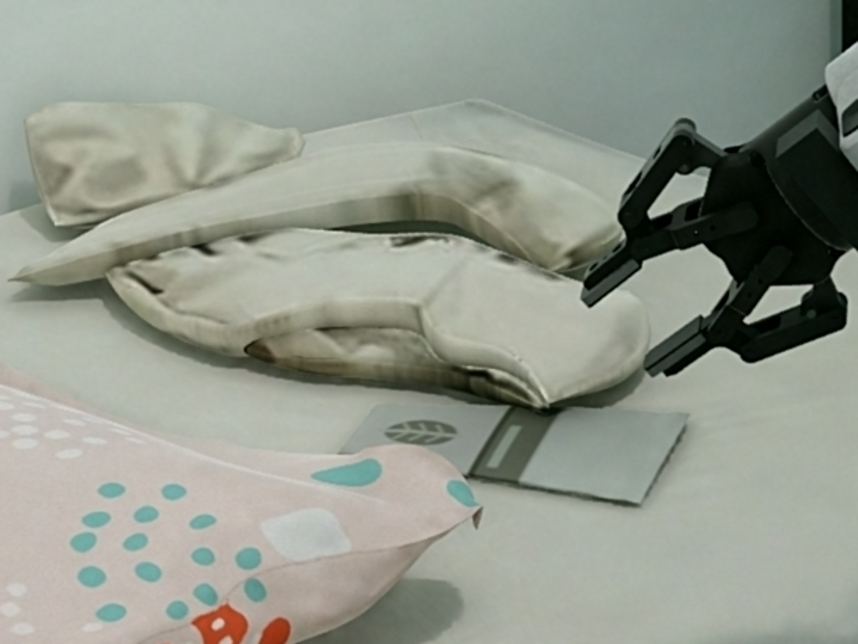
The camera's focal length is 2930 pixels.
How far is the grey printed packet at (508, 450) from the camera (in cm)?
188.9
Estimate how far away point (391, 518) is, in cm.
161.9
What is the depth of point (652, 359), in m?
1.521
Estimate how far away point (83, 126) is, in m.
2.249
